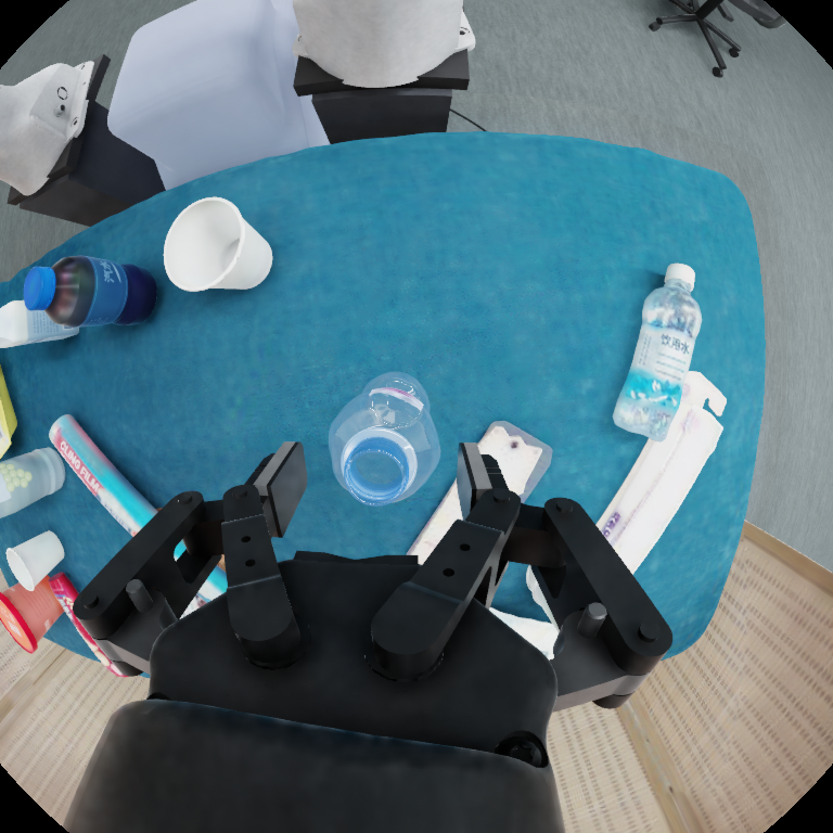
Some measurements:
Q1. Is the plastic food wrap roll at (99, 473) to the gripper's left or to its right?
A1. left

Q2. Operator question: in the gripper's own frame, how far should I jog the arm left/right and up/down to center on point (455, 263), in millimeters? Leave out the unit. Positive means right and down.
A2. 49, -86

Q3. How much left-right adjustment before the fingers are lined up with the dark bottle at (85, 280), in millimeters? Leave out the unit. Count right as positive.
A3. -247

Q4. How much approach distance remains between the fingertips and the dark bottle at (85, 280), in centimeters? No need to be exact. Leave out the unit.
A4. 9

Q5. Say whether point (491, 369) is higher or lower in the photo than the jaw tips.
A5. higher

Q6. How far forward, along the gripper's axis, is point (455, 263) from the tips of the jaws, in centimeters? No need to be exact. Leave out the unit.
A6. 20

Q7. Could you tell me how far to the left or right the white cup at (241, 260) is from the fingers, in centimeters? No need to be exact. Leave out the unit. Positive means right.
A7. -11

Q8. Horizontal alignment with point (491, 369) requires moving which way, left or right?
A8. right

